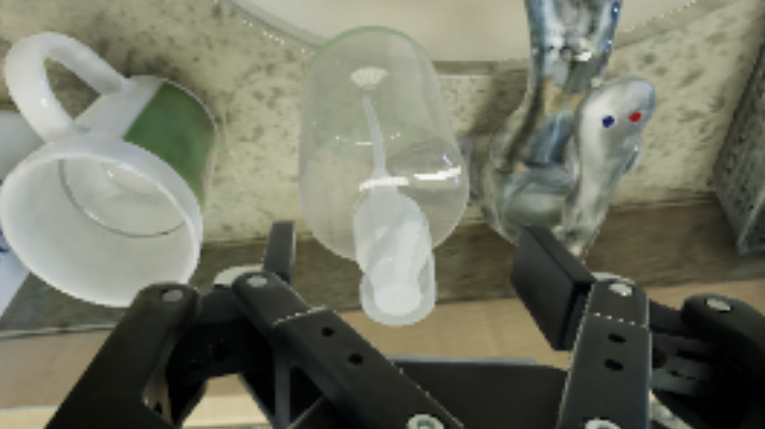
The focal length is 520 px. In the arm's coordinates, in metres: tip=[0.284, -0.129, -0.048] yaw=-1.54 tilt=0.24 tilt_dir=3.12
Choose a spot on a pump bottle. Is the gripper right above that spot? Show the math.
Pump bottle: at (381, 207)
Where the gripper would land: (390, 180)
Error right in the picture ≈ -0.004 m
Error up in the picture ≈ -0.005 m
Picture right, in the arm's axes = (cos(yaw), sin(yaw)) = (cos(-1.54), sin(-1.54)) = (0.031, -1.000)
Picture up, in the arm's axes = (-sin(yaw), cos(yaw)) = (1.000, 0.031)
Move = error right × picture right + error up × picture up = -0.004 × (0.031, -1.000) + (-0.005) × (1.000, 0.031) = (-0.005, 0.004) m
New position = tip + move = (0.284, -0.129) + (-0.005, 0.004) = (0.279, -0.125) m
Length of the move = √((-0.005)² + 0.004²) = 0.006 m
Lined up (within 0.02 m)? 0.006 < 0.02, so yes
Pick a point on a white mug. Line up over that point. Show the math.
White mug: at (88, 236)
Where the gripper would land: (390, 180)
Error right in the picture ≈ -0.155 m
Error up in the picture ≈ -0.074 m
Picture right, in the arm's axes = (cos(yaw), sin(yaw)) = (cos(-1.54), sin(-1.54)) = (0.031, -1.000)
Picture up, in the arm's axes = (-sin(yaw), cos(yaw)) = (1.000, 0.031)
Move = error right × picture right + error up × picture up = -0.155 × (0.031, -1.000) + (-0.074) × (1.000, 0.031) = (-0.079, 0.153) m
New position = tip + move = (0.284, -0.129) + (-0.079, 0.153) = (0.205, 0.024) m
Length of the move = √((-0.079)² + 0.153²) = 0.172 m
Already lined up (within 0.02 m)? 0.172 ≥ 0.02, so no
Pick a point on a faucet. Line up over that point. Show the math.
Faucet: at (586, 195)
Where the gripper would land: (390, 180)
Error right in the picture ≈ 0.083 m
Error up in the picture ≈ -0.011 m
Picture right, in the arm's axes = (cos(yaw), sin(yaw)) = (cos(-1.54), sin(-1.54)) = (0.031, -1.000)
Picture up, in the arm's axes = (-sin(yaw), cos(yaw)) = (1.000, 0.031)
Move = error right × picture right + error up × picture up = 0.083 × (0.031, -1.000) + (-0.011) × (1.000, 0.031) = (-0.008, -0.083) m
New position = tip + move = (0.284, -0.129) + (-0.008, -0.083) = (0.276, -0.212) m
Length of the move = √((-0.008)² + (-0.083)²) = 0.083 m
Already lined up (within 0.02 m)? 0.083 ≥ 0.02, so no
